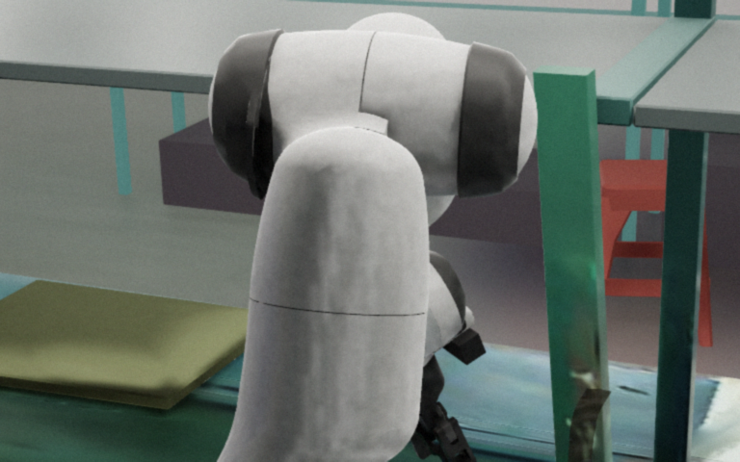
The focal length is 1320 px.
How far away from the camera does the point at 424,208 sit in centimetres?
79.6

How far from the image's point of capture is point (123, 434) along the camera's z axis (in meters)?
1.796

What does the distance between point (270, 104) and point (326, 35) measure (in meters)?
0.066

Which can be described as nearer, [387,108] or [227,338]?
[387,108]

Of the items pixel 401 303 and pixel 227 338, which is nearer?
pixel 401 303

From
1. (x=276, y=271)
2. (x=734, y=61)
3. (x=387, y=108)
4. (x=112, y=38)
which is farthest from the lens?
(x=112, y=38)

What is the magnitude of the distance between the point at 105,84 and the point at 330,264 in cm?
63.4

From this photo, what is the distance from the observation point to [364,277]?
759mm

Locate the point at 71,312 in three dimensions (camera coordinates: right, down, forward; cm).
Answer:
(-48.6, 13.3, 214.8)

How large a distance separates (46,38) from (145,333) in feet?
2.268

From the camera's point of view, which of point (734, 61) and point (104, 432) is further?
point (104, 432)

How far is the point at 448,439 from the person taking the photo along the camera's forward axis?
1.339 m

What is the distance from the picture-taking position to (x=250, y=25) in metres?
1.527

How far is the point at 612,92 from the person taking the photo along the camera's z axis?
113.6 cm

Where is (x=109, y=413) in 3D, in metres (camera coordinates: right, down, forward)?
(-0.368, 0.258, 1.858)

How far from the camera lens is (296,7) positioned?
1.646m

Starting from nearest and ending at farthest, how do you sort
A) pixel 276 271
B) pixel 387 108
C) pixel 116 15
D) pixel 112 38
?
pixel 276 271 → pixel 387 108 → pixel 112 38 → pixel 116 15

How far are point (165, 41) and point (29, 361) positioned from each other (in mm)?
721

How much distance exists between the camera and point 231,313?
2129mm

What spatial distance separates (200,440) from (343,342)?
3.484 ft

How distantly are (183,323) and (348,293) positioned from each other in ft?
4.491

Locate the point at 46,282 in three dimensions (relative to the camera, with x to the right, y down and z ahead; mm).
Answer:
(-560, 89, 2281)

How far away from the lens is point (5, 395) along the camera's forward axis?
6.306 feet
